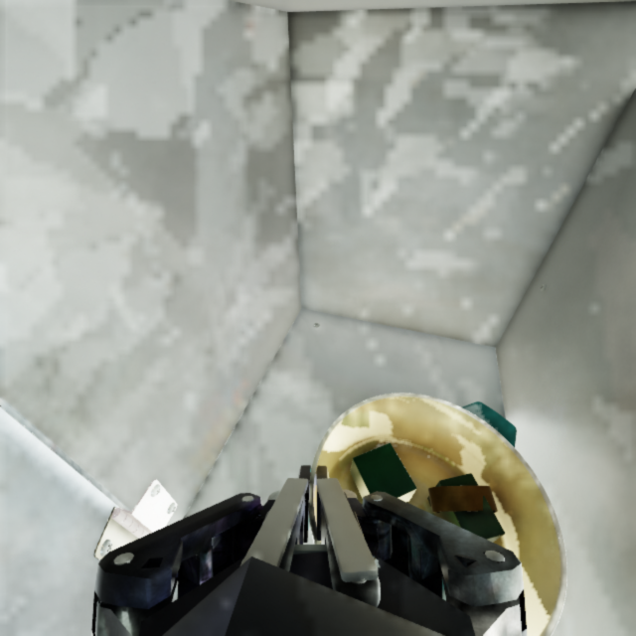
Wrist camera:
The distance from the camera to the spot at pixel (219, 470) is 25.7 cm.
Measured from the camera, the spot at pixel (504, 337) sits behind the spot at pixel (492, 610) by 25.3 cm.
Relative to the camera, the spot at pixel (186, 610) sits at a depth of 8.1 cm.
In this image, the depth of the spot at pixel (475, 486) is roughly 18.9 cm.
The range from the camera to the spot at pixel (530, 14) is 19.5 cm.
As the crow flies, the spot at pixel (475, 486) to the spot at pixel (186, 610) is 17.0 cm.
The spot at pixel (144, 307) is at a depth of 15.6 cm.
